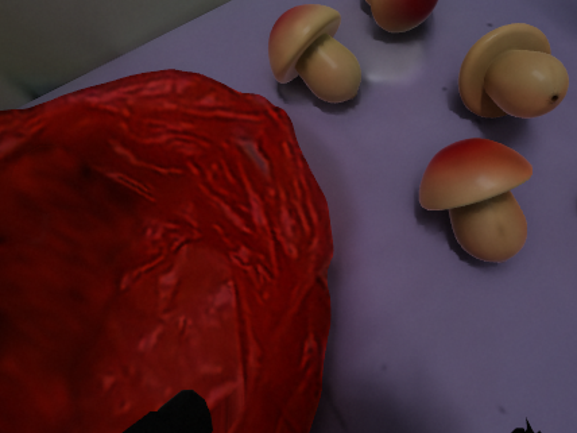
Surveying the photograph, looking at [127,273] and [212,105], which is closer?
[212,105]

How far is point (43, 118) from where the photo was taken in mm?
219

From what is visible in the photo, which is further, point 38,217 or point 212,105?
point 38,217

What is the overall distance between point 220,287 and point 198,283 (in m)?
0.01

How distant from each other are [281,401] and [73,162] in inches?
7.82

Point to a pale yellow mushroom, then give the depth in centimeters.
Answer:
(495, 66), 18.8 centimeters

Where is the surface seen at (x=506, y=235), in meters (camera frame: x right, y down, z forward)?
(0.124, 0.009, 0.169)

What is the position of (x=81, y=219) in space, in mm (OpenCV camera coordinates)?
(-140, -4, 253)

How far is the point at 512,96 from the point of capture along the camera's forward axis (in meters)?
0.17

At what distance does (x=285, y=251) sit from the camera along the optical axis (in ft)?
0.61

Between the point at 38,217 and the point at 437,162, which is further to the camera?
the point at 38,217

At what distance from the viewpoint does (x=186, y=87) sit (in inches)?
7.52

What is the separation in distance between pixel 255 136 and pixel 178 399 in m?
0.13

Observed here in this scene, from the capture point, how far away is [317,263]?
0.592 feet

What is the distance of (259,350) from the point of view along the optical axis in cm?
20.0

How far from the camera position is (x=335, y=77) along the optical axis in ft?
0.70

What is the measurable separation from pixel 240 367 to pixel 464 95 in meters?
0.23

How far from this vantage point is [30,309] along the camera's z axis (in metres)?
0.24
